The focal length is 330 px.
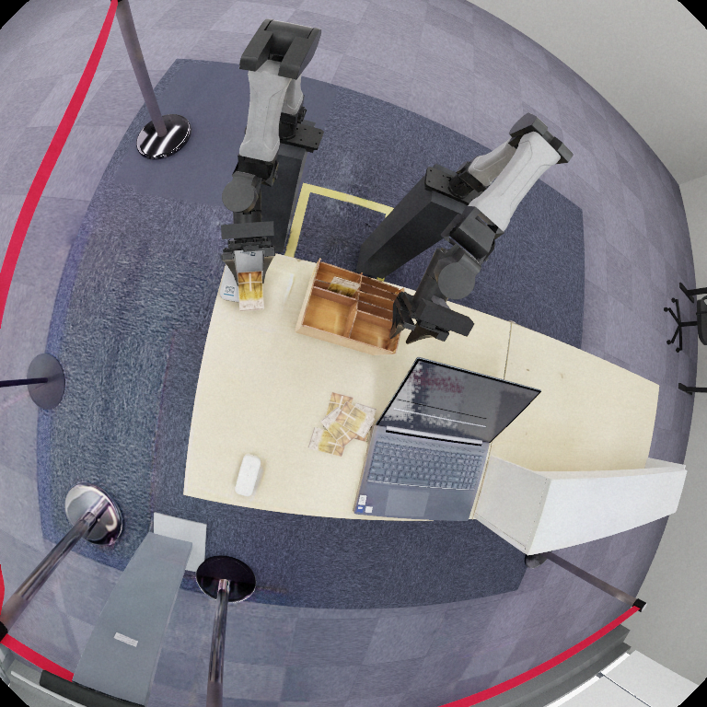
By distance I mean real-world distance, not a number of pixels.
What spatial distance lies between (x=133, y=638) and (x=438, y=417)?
1.17m

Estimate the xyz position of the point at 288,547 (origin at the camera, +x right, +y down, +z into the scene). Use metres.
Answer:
(-0.326, 0.973, 1.444)

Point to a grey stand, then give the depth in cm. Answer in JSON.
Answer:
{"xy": [140, 614], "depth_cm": 70.9}

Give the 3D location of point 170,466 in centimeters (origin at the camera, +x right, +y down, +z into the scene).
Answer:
(-84.9, 52.4, 131.4)

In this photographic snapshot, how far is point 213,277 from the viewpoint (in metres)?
1.39

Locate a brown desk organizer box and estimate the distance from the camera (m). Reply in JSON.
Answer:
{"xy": [333, 318], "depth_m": 0.691}

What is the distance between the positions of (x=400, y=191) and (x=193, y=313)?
4.066ft

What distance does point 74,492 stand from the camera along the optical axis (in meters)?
1.13

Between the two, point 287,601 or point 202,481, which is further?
point 287,601

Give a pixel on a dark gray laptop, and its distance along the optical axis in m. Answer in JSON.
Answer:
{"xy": [444, 446], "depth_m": 0.819}

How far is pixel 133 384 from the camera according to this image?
1279 mm

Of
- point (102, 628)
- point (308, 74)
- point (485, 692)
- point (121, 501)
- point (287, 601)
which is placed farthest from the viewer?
point (308, 74)

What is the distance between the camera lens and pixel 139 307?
1.29m

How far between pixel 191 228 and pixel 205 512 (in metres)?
1.35

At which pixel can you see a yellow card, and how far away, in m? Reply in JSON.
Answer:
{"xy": [252, 300], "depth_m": 0.689}

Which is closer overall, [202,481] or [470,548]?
[202,481]

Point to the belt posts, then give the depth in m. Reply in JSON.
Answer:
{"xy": [168, 136], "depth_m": 1.284}

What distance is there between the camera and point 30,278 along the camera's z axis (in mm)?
1112

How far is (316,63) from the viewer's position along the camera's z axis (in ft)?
5.05

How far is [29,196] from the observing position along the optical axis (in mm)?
476

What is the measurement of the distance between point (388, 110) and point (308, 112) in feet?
1.64

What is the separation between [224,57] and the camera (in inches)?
54.44
